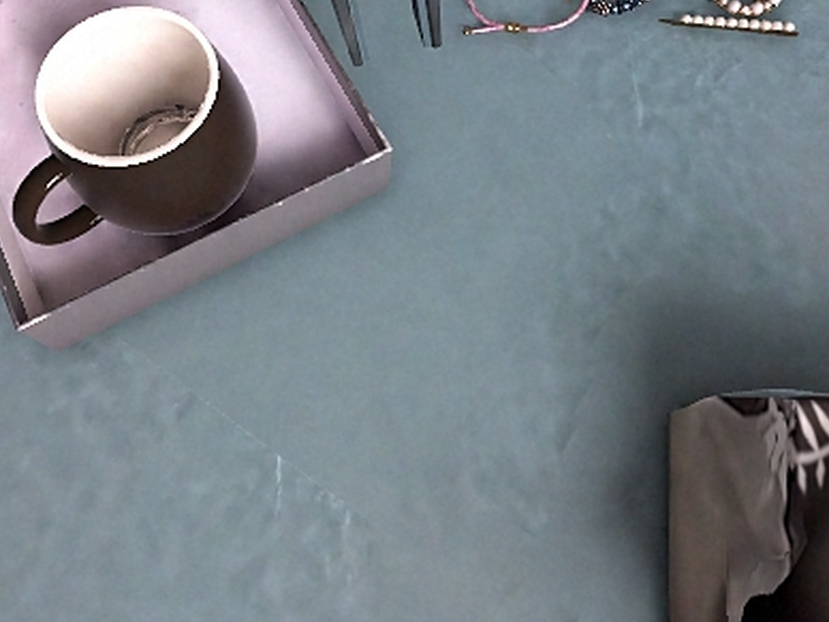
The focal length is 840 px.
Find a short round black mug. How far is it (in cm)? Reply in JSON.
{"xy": [197, 167], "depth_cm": 33.2}
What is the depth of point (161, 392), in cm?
36.0
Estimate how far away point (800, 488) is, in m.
0.27
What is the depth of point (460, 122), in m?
0.41
